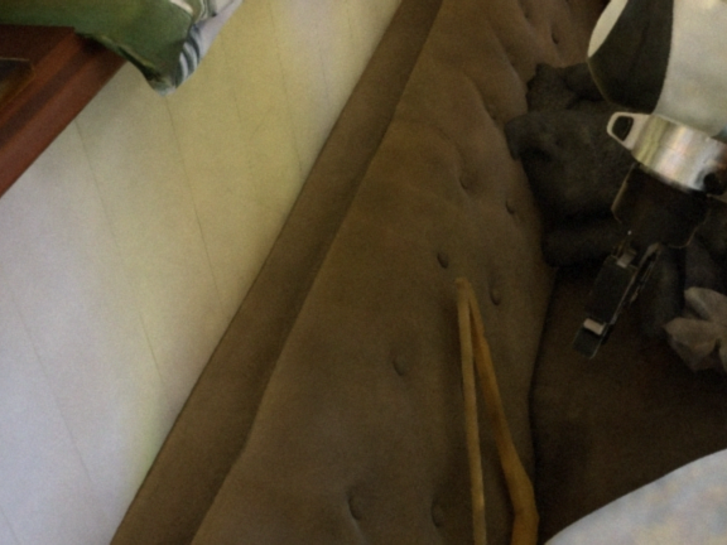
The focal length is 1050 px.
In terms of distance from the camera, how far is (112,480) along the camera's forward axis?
78.1 cm

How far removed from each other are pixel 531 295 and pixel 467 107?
9.65 inches

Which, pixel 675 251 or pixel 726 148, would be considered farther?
pixel 675 251

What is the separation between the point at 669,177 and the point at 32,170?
0.51 metres

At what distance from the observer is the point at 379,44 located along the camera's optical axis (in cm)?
142.9

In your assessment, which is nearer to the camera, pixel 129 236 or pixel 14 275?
pixel 14 275

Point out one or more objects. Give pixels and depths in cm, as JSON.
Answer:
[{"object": "wooden hanger", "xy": [521, 527], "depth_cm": 103.2}]

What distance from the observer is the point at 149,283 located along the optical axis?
2.705 feet

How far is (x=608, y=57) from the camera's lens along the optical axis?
0.77 m

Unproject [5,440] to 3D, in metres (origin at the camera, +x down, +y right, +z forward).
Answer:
(0.103, -0.219, 0.649)

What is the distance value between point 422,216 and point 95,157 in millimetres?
440

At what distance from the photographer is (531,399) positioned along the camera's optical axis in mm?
1180

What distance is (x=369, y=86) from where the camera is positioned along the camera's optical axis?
1.33m

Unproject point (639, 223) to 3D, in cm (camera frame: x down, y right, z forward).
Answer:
(-4.2, 23.9, 89.7)

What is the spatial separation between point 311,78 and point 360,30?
21.8 centimetres

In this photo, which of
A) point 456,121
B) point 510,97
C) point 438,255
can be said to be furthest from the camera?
point 510,97

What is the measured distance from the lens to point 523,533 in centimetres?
103.0

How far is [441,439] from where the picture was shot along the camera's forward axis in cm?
96.8
